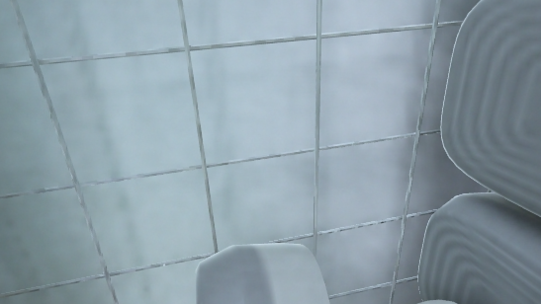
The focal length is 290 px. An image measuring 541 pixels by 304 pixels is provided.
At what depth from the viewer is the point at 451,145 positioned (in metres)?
0.144

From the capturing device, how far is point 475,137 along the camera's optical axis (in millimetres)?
131

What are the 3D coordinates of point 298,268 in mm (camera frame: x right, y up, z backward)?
(9, -42, -105)

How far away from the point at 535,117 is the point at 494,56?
2.8 cm

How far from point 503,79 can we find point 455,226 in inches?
2.77

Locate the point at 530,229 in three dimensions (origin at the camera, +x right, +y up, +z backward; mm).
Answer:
(104, -31, -124)

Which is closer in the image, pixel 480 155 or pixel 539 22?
pixel 539 22

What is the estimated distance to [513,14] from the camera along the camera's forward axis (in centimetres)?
11.0

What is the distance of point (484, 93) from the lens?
12.4 cm

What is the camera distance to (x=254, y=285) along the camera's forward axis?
0.096 metres

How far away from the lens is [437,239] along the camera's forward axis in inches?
6.28

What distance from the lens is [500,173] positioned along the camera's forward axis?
0.400 feet

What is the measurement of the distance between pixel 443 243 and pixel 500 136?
0.064 metres

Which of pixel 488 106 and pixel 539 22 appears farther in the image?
pixel 488 106

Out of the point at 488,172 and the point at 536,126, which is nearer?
the point at 536,126

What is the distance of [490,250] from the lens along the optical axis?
5.12 inches

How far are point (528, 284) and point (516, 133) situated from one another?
5.7cm

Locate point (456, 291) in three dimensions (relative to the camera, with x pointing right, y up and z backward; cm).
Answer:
(9.2, -7.0, -15.1)

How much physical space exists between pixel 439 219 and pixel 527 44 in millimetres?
87

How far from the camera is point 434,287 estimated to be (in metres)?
0.166
